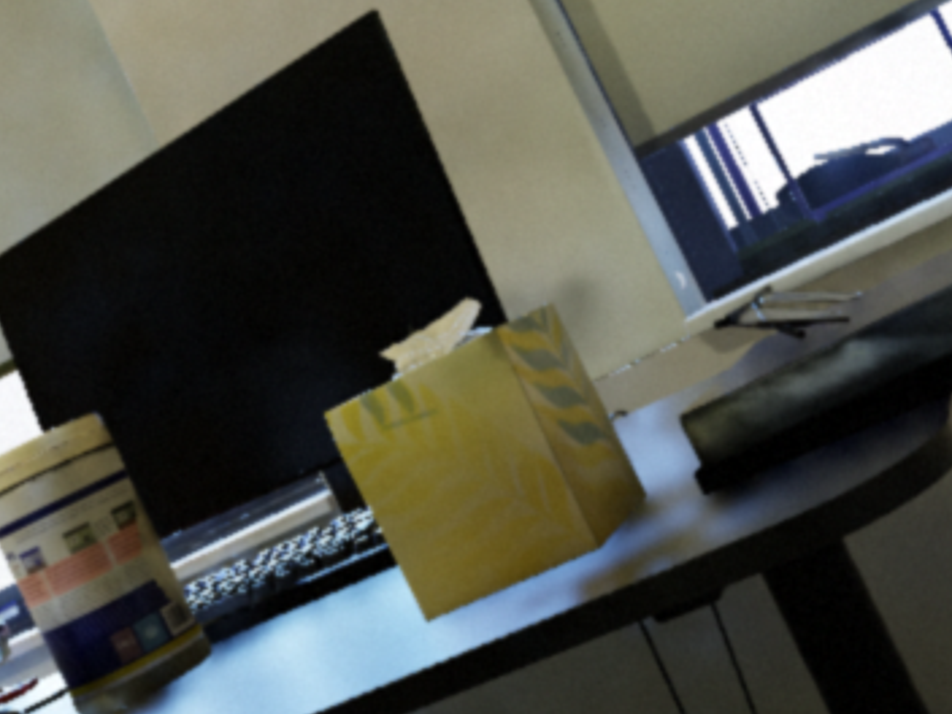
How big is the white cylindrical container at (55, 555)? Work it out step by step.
Actual size ≈ 20.6 cm
Edges: (29, 440), (151, 693)
Size in the image = sqrt((151 - 29)^2 + (693 - 440)^2) = 281 px
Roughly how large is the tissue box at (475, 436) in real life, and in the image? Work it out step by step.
Actual size ≈ 14.6 cm
Edges: (423, 330), (542, 573)
Size in the image = sqrt((542 - 423)^2 + (573 - 330)^2) = 271 px
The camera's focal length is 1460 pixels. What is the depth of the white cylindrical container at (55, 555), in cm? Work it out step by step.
Depth = focal length * actual size / size in the image = 1460 * 20.6 / 281 = 107.0 cm
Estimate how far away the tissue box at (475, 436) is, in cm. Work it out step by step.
Depth = focal length * actual size / size in the image = 1460 * 14.6 / 271 = 78.7 cm
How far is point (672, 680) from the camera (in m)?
1.61
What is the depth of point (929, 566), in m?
1.51
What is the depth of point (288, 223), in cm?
119.9
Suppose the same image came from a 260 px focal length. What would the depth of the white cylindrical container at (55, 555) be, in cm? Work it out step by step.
Depth = focal length * actual size / size in the image = 260 * 20.6 / 281 = 19.1 cm
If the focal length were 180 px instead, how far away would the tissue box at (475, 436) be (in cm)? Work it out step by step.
Depth = focal length * actual size / size in the image = 180 * 14.6 / 271 = 9.7 cm
